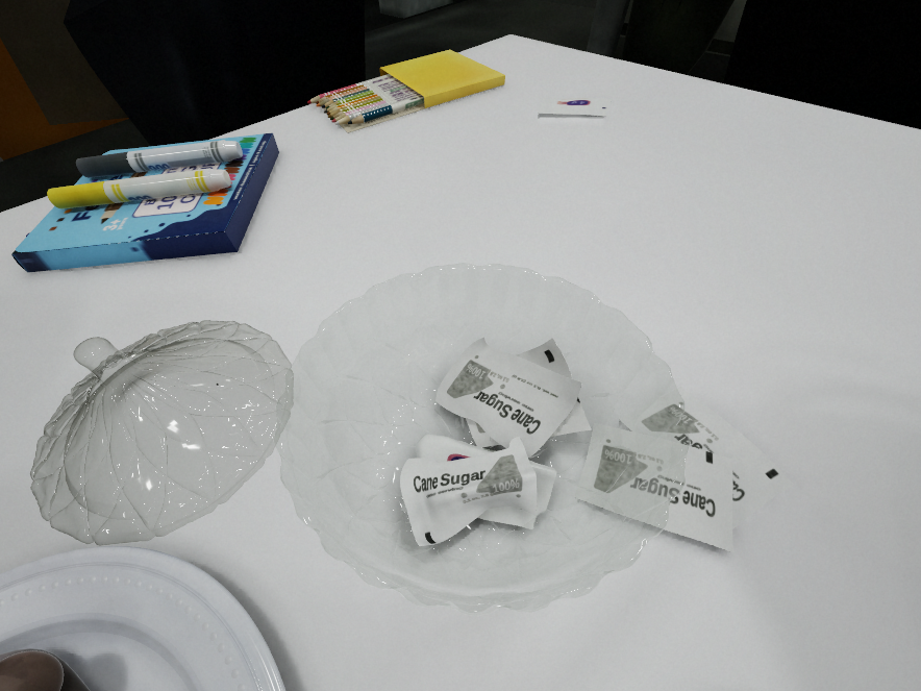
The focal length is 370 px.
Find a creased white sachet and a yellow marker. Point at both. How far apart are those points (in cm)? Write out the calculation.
Creased white sachet: pixel (455, 500), depth ≈ 13.3 cm
Yellow marker: pixel (141, 189), depth ≈ 27.6 cm
Difference in the image plane ≈ 29.6 cm
Depth difference = 27.6 - 13.3 = 14.3 cm
Distance = sqrt(difference in the image plane^2 + depth difference^2) = sqrt(29.6^2 + 14.3^2) = 32.9 cm
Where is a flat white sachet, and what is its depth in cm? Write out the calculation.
Position in the image: (482, 376)
Edge pixels: (449, 372), (561, 423)
Size in the image = sqrt((561 - 449)^2 + (423 - 372)^2) = 123 px
Real size ≈ 5.4 cm
Distance from the camera = focal length * real size / size in the image = 370 * 5.4 / 123 = 16.2 cm
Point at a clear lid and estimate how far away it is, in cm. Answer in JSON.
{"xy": [168, 471], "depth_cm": 15.6}
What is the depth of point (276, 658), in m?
0.13
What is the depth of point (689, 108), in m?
0.33
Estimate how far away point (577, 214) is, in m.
0.26
